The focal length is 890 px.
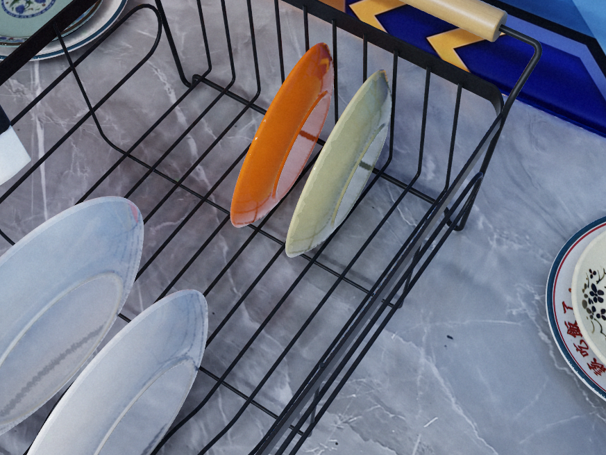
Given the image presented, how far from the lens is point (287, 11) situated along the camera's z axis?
85.9cm

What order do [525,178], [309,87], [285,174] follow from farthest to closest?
[525,178]
[285,174]
[309,87]

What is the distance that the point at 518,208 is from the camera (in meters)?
0.726

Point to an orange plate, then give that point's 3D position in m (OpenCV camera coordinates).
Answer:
(304, 110), at (0.001, -0.081, 0.617)

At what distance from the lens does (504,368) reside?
2.130 feet

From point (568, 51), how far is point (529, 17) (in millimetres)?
43

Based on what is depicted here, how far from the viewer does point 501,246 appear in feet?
2.314

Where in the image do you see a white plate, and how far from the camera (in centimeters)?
(64, 294), 46.4 centimeters

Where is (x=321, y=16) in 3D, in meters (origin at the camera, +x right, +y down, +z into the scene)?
(0.013, -0.153, 0.644)

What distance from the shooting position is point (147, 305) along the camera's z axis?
2.248 feet

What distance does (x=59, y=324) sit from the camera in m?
0.487

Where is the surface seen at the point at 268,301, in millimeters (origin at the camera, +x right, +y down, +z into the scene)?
(-26, 57, 683)

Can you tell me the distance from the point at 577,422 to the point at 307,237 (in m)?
0.231

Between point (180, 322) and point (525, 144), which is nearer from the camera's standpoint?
point (180, 322)

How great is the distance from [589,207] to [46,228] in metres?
0.461

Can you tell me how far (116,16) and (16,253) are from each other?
1.472 ft

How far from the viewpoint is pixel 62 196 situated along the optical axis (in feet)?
2.431

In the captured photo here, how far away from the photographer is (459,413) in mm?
632

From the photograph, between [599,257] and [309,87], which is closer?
[309,87]
